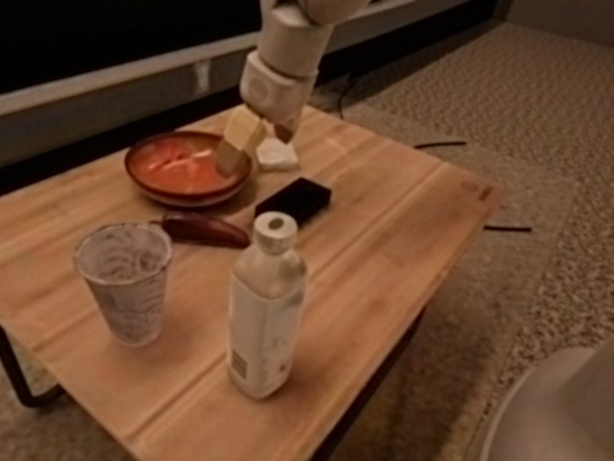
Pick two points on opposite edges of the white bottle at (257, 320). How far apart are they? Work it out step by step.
Physical span ≈ 6.8 cm
Edge pixels: (229, 319), (299, 323)
Span in the image = √((299 - 229)² + (323 - 319)²) = 70 px
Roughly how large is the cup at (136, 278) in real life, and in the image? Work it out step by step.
Physical span ≈ 12.7 cm
Edge pixels: (107, 224), (161, 323)
Span in the image = √((161 - 107)² + (323 - 224)²) = 113 px
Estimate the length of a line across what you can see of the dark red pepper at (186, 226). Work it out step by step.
Physical span ≈ 14.4 cm
Edge pixels: (148, 221), (246, 234)
Span in the image = √((246 - 148)² + (234 - 221)²) = 99 px
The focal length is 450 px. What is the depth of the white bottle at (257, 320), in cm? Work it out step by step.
Distance from the camera = focal length × physical span / span in the image = 450 × 6.8 / 70 = 43.7 cm
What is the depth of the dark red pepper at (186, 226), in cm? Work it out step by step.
Distance from the camera = focal length × physical span / span in the image = 450 × 14.4 / 99 = 65.5 cm
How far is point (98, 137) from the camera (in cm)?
142.1
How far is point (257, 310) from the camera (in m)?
0.391
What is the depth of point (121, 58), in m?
1.355
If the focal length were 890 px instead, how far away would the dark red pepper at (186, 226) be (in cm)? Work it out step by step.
Distance from the camera = focal length × physical span / span in the image = 890 × 14.4 / 99 = 129.5 cm
